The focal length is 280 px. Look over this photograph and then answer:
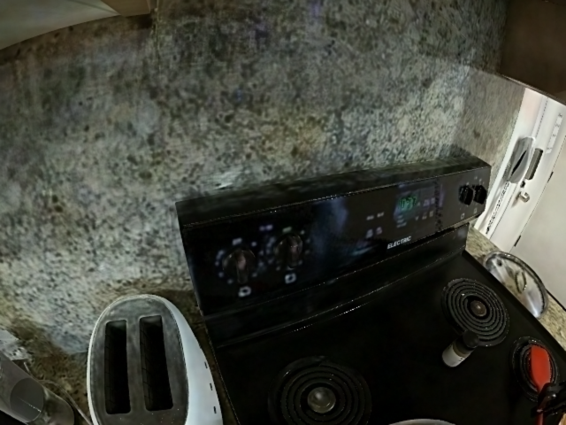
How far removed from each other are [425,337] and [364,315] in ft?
0.477

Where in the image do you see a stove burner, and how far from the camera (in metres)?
(516, 346), 0.438 metres

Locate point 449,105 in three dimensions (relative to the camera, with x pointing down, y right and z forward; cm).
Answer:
(-22.9, 35.8, 49.3)

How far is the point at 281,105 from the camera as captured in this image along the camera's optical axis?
0.358m

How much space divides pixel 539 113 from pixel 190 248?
1.384 meters

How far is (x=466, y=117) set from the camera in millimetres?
539

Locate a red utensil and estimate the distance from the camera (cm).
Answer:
(543, 374), 32.0 cm

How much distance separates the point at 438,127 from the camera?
515 mm

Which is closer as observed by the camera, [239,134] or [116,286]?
[239,134]

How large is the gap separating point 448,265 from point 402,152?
1.258ft

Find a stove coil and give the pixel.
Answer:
(319, 400)

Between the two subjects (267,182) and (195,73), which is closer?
(195,73)

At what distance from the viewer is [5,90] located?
0.603ft

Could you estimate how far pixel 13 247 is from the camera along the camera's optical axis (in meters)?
0.280

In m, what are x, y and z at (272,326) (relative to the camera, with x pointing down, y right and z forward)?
(0.211, -0.019, 0.487)

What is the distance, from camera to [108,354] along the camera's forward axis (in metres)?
0.309

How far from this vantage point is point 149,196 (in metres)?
0.350

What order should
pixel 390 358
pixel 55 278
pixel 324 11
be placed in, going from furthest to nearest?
pixel 390 358 → pixel 55 278 → pixel 324 11

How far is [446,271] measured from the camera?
0.653 meters

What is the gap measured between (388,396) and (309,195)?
0.381 m
